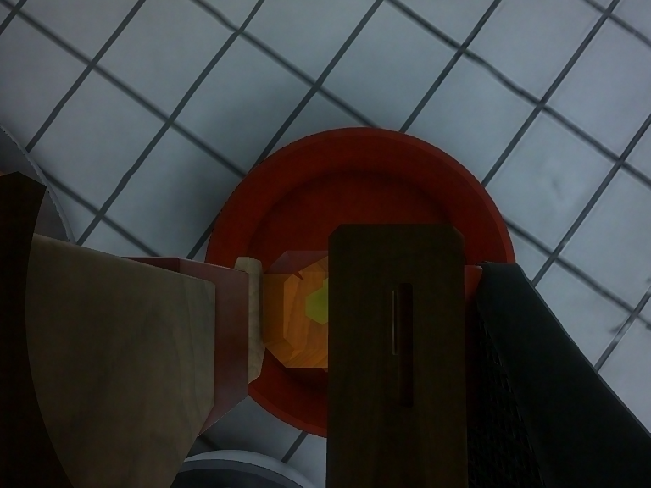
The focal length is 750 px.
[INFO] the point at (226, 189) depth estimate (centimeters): 30.8
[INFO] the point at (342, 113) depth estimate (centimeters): 31.0
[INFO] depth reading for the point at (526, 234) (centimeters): 30.5
